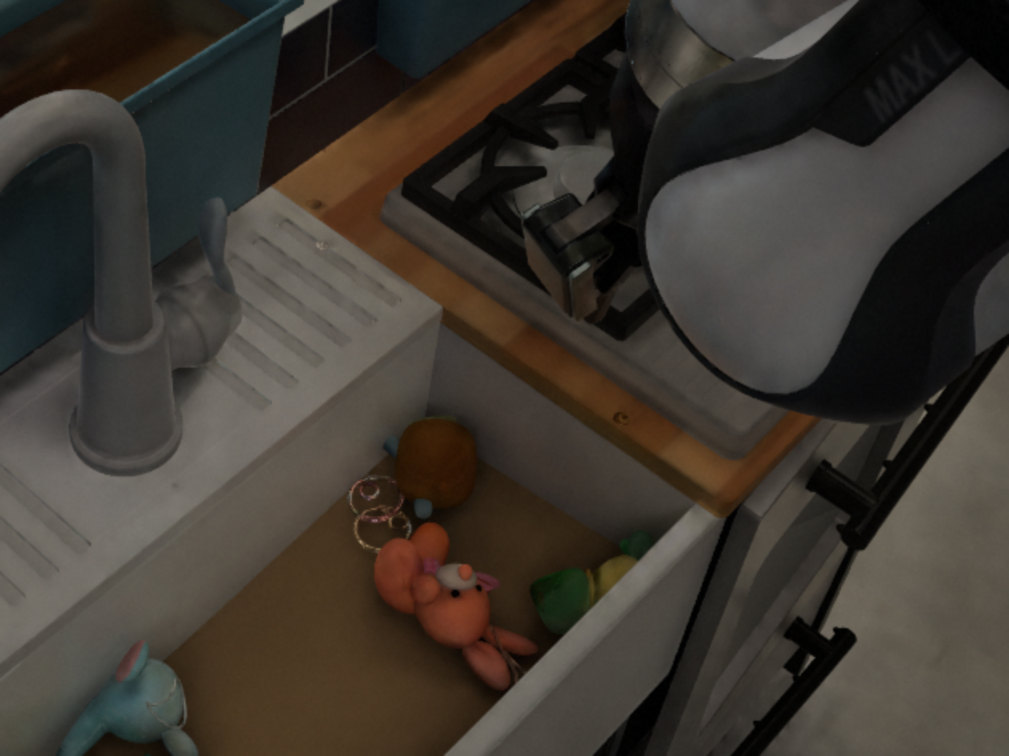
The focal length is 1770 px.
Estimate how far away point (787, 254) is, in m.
0.417
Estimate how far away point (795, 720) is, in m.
1.347
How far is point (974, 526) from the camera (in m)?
1.476
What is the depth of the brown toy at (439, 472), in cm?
87.5
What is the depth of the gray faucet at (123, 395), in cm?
78.5
